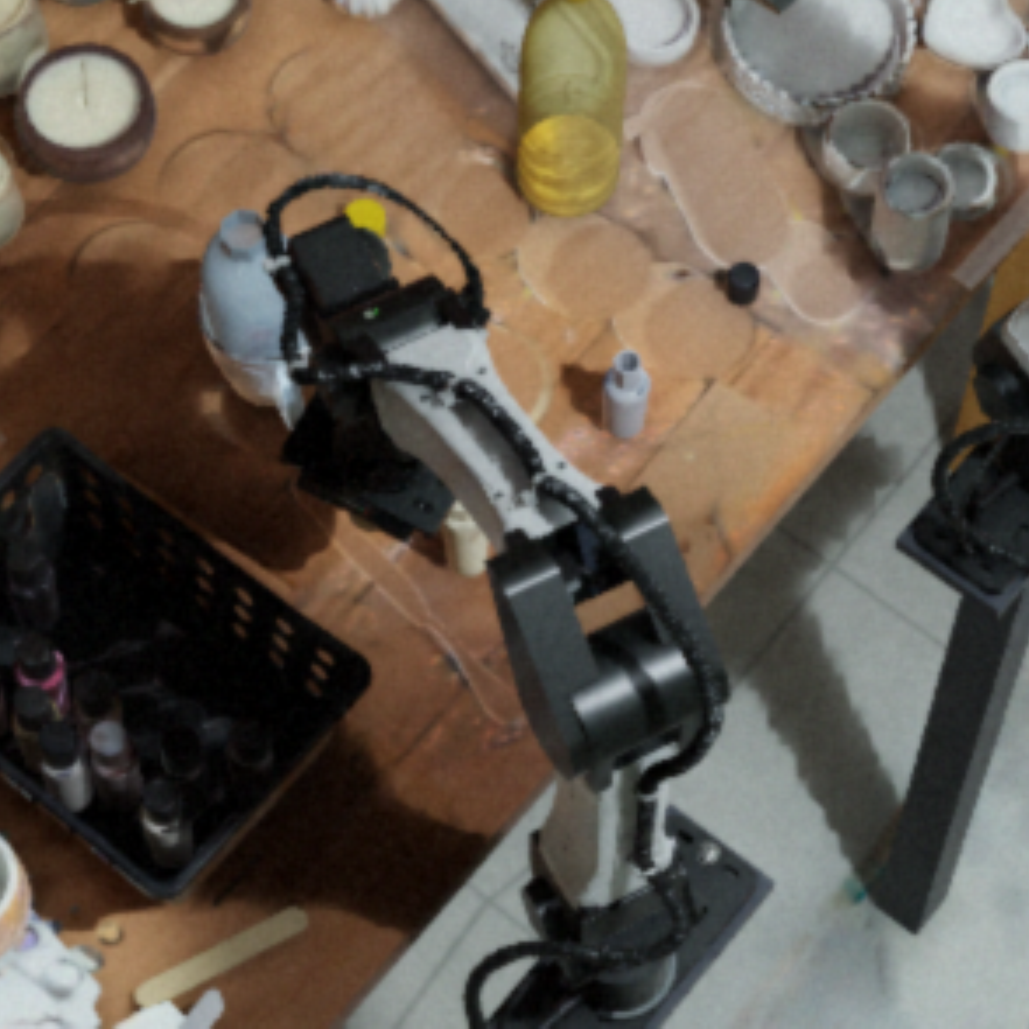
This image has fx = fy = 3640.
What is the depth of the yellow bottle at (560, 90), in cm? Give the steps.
Actual span ≈ 6.8 cm
Opposite edges: (518, 89), (626, 92)
Span in pixels = √((626 − 518)² + (92 − 89)²) = 108 px
Distance from the camera = focal length × actual span ÷ span in pixels = 3640 × 6.8 ÷ 108 = 229.2 cm
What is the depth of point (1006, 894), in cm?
305.7
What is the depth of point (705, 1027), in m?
2.993
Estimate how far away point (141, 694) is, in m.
2.237
